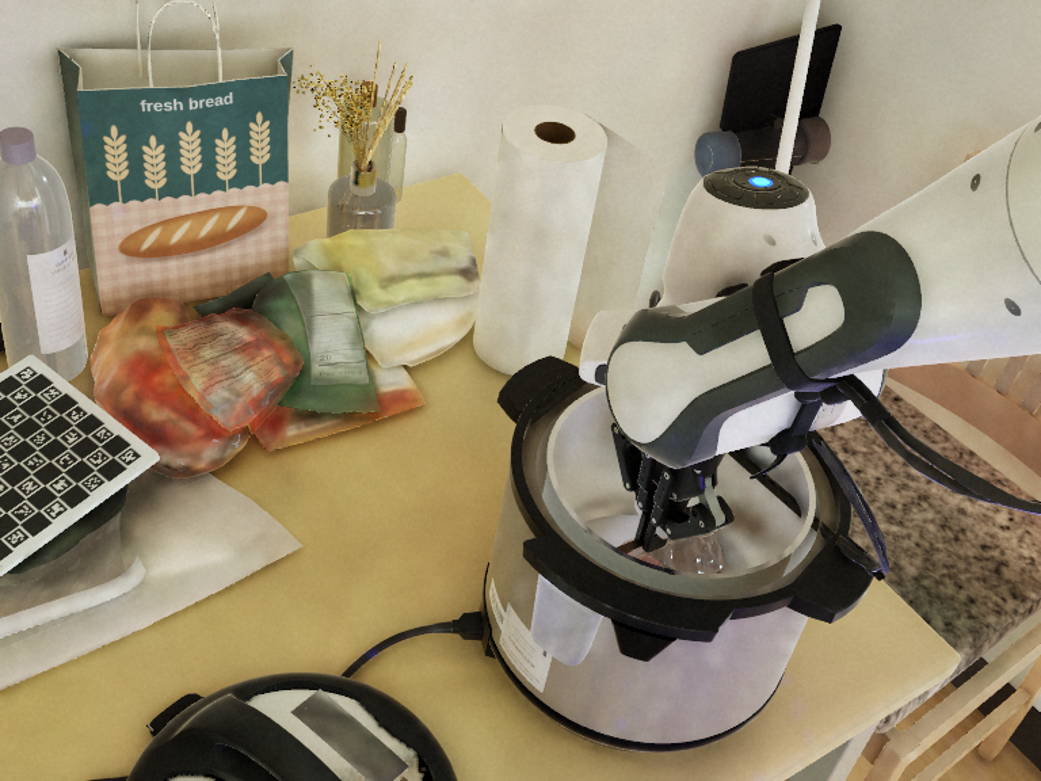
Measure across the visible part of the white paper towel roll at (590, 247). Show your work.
Real span ~ 16.4 cm
Opposite edges: (487, 234), (646, 255)
Span in the image = sqrt((646 - 487)**2 + (255 - 234)**2) = 160 px
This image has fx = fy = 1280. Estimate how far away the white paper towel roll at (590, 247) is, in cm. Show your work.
Depth = focal length * real span / span in the image = 1280 * 16.4 / 160 = 131.2 cm
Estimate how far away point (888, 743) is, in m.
1.470
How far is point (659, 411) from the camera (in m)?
0.753
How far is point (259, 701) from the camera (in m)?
1.020
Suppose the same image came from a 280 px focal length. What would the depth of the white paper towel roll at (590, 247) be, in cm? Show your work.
Depth = focal length * real span / span in the image = 280 * 16.4 / 160 = 28.7 cm
